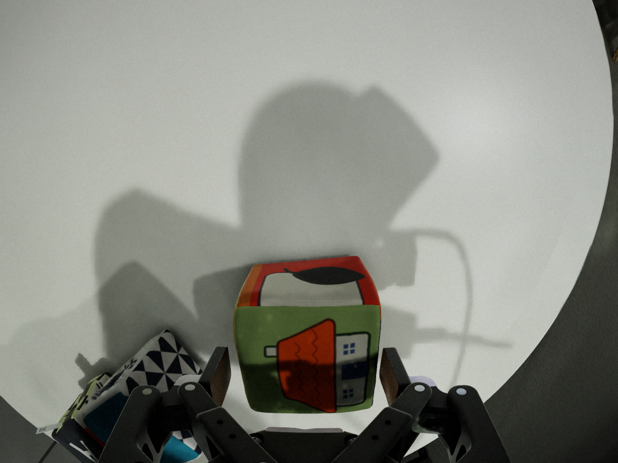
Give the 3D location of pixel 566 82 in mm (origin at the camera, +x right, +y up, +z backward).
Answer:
(230, 133, -196)

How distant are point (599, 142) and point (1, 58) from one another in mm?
605

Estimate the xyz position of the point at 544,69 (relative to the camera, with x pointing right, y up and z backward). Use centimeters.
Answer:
(20.2, 13.9, -19.4)

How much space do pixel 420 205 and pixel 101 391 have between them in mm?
277

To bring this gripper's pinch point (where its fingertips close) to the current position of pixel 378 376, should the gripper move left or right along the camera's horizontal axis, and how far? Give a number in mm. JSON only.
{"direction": "right", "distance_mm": 63}

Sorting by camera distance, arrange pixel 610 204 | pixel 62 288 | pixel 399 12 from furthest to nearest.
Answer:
pixel 610 204 → pixel 62 288 → pixel 399 12

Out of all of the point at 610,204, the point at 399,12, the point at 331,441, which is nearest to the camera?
the point at 331,441

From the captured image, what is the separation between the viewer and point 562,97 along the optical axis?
0.20 metres

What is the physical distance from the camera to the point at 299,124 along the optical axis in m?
0.21

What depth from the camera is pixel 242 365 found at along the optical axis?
0.16 meters

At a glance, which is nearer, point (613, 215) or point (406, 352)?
point (406, 352)

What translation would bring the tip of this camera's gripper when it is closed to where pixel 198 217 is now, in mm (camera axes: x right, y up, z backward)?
(-78, 82, -42)

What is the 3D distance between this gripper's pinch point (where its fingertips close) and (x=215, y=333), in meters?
0.10

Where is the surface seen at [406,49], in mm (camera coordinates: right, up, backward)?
(70, 130, -195)

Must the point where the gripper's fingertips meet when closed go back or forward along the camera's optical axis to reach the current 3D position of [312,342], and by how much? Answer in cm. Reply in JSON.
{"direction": "back", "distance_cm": 2.4}

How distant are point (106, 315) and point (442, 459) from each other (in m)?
1.77

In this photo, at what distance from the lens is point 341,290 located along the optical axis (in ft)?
0.54

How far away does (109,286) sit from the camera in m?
0.23

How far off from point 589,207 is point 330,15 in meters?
0.29

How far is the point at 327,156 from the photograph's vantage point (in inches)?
8.38

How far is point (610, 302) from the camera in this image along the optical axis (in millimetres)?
1085

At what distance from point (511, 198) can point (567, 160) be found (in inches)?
2.96

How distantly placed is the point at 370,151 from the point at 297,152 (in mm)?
50

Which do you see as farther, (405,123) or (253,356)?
(405,123)

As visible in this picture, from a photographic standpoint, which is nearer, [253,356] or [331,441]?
[331,441]

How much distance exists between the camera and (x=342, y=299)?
15.6cm

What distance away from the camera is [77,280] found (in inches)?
9.19
